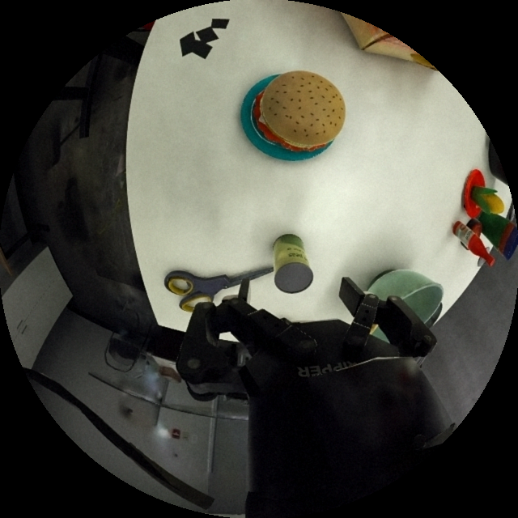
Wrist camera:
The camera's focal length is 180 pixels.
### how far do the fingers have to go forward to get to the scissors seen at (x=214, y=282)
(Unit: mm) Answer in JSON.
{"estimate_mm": 81}

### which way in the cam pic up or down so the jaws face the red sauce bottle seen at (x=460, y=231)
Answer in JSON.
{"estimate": "up"}

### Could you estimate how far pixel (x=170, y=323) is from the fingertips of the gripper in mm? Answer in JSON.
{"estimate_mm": 332}

